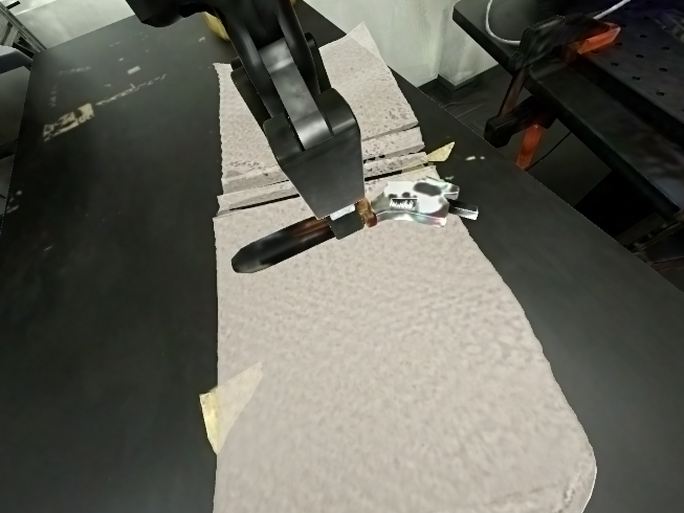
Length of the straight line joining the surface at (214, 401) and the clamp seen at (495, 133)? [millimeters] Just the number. 392
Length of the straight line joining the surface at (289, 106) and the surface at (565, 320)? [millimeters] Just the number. 211
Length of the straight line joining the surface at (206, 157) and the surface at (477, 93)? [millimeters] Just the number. 1576
